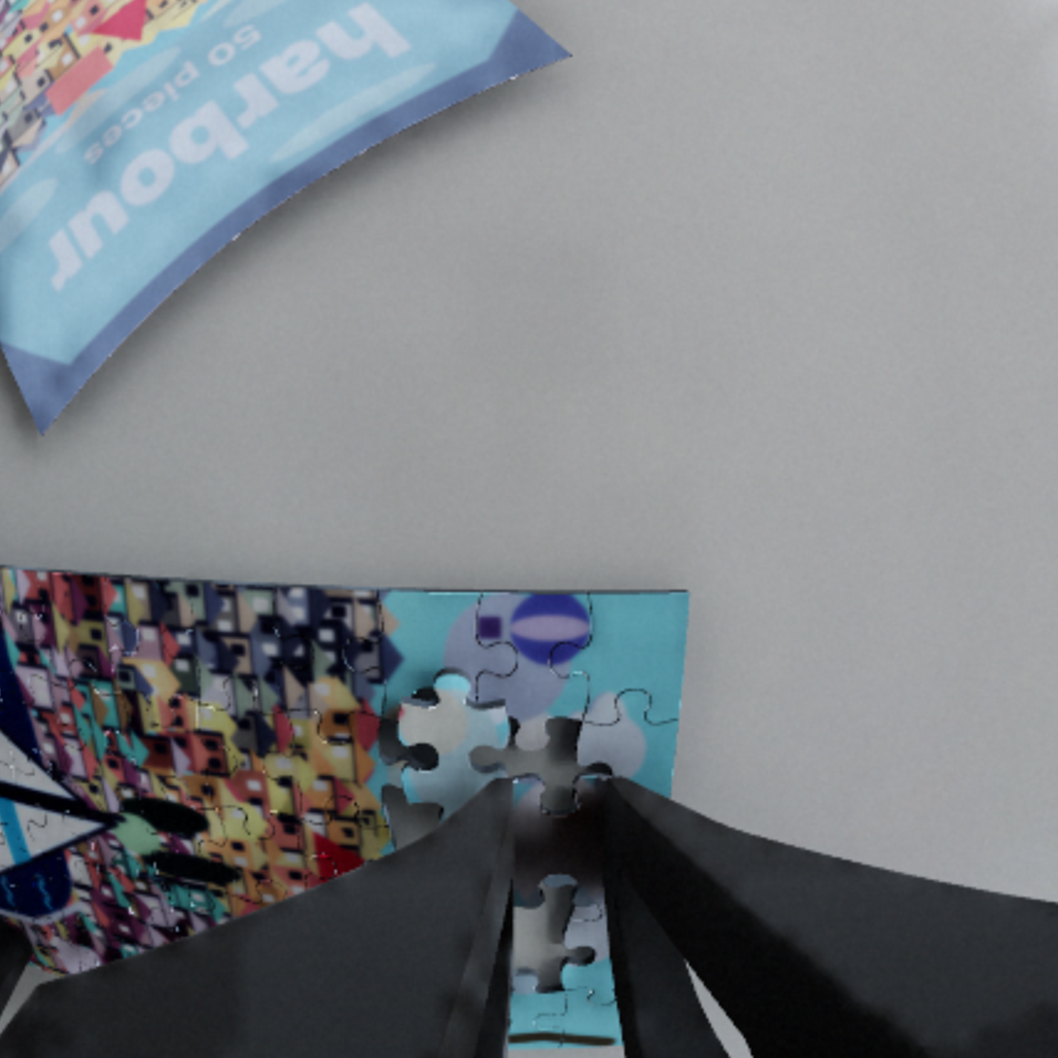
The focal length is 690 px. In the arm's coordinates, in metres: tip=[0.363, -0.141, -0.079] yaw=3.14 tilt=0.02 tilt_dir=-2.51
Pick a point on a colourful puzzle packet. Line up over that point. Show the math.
Colourful puzzle packet: pixel (281, 45)
Where the gripper would land: (553, 777)
Error right in the picture ~ -0.040 m
Error up in the picture ~ 0.111 m
Picture right, in the arm's axes = (cos(yaw), sin(yaw)) = (cos(3.14), sin(3.14)) = (-1.000, 0.002)
Picture up, in the arm's axes = (-sin(yaw), cos(yaw)) = (-0.002, -1.000)
Move = error right * picture right + error up * picture up = -0.040 * (-1.000, 0.002) + 0.111 * (-0.002, -1.000) = (0.040, -0.111) m
Goal = tip + move = (0.363, -0.141) + (0.040, -0.111) = (0.403, -0.252) m
Distance to move = sqrt(0.040**2 + (-0.111)**2) = 0.118 m
Lined up to begin with (within 0.02 m)? 0.118 >= 0.02, so no
